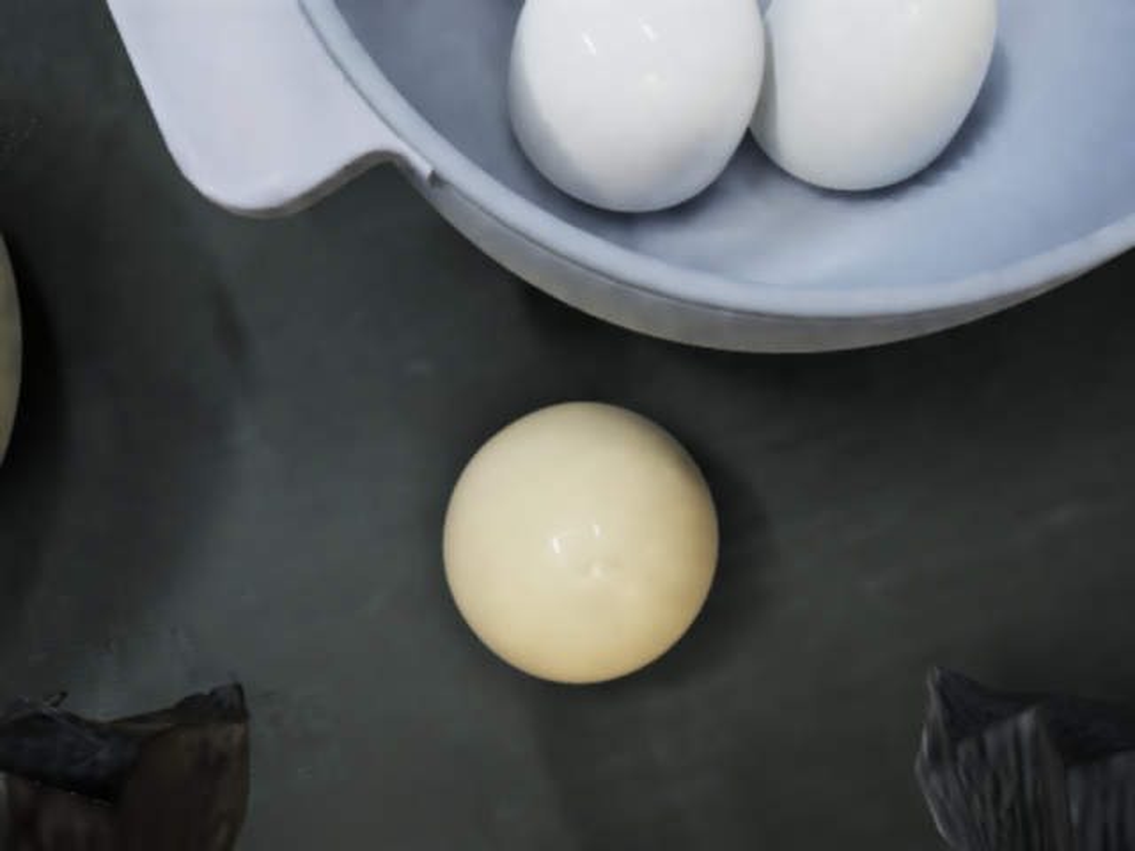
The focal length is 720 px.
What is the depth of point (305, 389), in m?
0.121
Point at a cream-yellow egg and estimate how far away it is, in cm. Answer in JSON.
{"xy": [575, 543], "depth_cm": 8.4}
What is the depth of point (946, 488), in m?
0.120
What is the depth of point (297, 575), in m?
0.117
